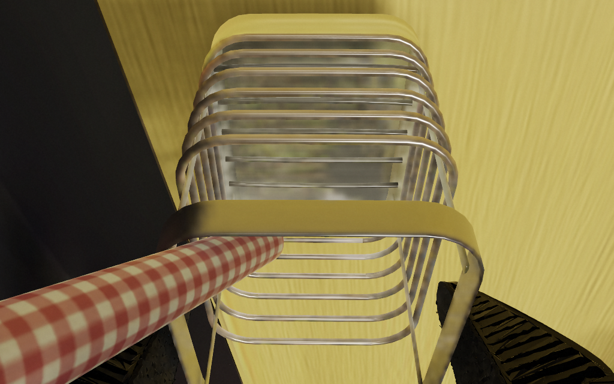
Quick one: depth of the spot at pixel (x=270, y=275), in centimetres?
22.4 cm.
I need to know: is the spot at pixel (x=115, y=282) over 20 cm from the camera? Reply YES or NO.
NO.
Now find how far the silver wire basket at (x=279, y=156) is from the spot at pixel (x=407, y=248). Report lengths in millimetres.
64 mm.
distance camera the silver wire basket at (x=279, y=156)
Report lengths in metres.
0.222 m.
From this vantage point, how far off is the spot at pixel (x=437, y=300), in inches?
6.6 in.
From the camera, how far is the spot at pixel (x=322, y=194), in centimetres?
23.8 cm.
